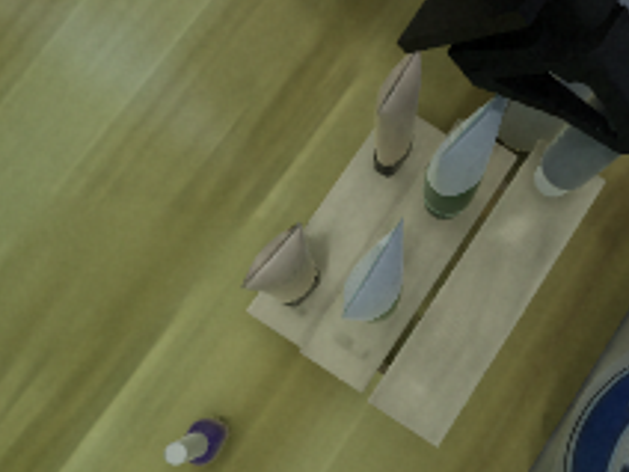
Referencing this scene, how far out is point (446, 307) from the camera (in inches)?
12.74

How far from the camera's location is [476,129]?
26.1cm

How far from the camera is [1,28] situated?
0.536m

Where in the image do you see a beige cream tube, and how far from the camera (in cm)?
(298, 268), 32.3 cm

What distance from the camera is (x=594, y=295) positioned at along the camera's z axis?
426 millimetres

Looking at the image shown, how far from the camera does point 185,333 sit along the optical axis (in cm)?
45.9

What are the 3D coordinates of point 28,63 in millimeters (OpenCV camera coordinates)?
(-219, -131, 526)

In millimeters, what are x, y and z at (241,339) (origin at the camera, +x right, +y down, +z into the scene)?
(-51, 86, 453)

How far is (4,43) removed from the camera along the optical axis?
0.532m

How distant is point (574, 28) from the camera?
17.6 cm

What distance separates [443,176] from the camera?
11.00 inches
